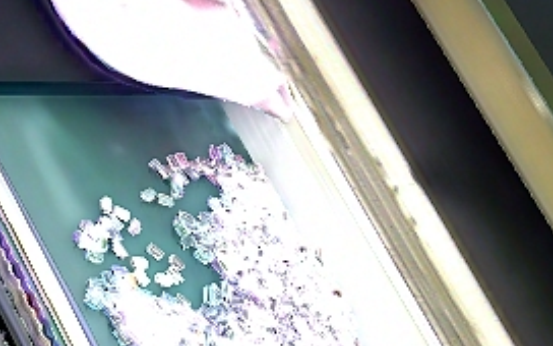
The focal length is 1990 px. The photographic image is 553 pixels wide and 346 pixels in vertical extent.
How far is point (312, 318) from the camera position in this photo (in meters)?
1.142

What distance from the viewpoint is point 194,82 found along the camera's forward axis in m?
1.174

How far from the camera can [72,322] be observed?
104.2 cm

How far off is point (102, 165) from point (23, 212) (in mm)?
79

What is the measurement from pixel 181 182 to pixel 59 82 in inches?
3.64

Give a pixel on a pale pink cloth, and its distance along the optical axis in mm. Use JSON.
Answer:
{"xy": [165, 27], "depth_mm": 1168}

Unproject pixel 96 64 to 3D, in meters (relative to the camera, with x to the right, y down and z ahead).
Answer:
(-0.104, -0.063, 1.162)

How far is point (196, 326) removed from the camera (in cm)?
109.4

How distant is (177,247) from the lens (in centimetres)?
113.4

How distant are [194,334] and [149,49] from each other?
17.7 centimetres

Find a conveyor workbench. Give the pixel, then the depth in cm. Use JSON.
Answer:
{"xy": [1, 196], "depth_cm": 106.9}

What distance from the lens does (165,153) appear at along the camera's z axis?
118.1cm

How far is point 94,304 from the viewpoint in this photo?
1.054 metres

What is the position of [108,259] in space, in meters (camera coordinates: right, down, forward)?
(-0.092, 0.047, 1.090)

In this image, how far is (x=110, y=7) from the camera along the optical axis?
116.1 cm
